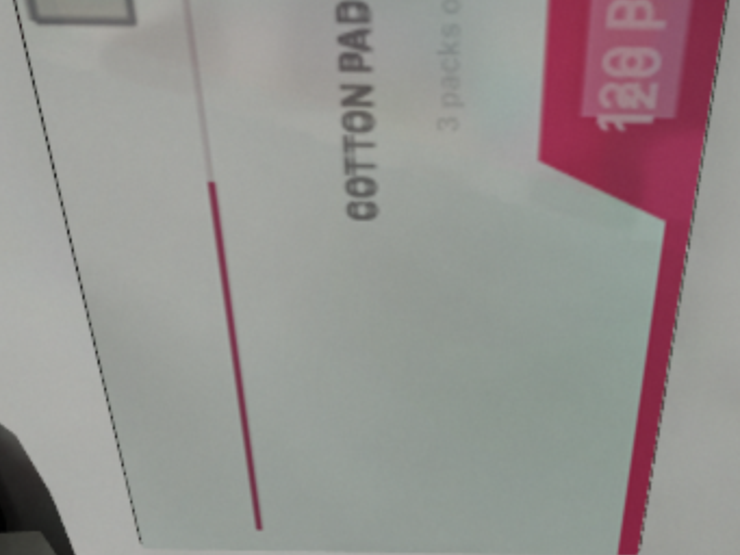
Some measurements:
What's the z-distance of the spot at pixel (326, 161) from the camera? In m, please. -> 0.136
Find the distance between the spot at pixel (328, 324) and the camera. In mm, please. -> 151
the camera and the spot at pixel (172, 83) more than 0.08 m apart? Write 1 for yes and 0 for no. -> 1
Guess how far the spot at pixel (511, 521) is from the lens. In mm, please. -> 172
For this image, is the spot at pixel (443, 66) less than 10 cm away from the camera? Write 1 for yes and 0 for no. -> 0
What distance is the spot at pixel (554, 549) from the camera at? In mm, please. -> 175
